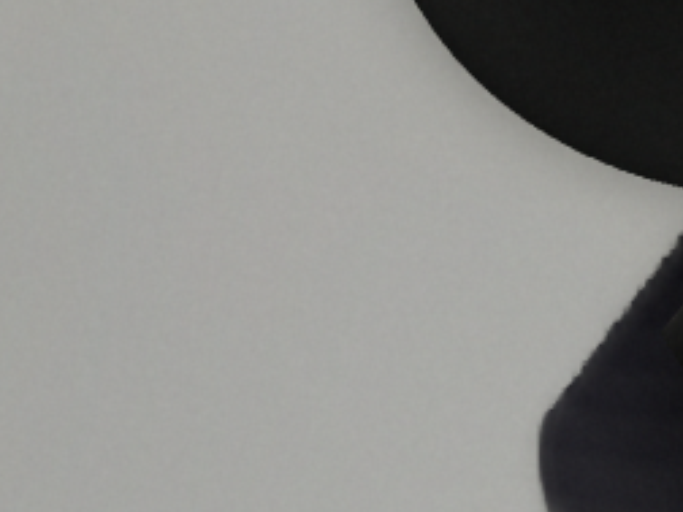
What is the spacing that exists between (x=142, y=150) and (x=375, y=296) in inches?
1.02

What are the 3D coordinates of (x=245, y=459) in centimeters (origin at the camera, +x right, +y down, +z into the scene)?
(-0.8, 1.7, 16.0)

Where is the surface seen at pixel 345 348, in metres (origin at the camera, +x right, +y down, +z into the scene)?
(0.000, 0.008, 0.162)

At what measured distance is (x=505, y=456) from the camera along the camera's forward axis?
0.157 meters

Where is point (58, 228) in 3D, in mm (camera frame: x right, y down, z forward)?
(-25, -2, 170)

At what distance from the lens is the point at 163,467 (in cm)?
16.1

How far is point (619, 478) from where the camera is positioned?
0.155m

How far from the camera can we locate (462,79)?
16.8 centimetres

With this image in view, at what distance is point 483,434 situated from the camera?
0.158m

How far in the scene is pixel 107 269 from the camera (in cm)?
16.8

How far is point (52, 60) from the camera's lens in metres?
0.175

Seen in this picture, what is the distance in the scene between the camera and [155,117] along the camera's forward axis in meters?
0.172

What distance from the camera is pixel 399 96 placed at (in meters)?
0.169
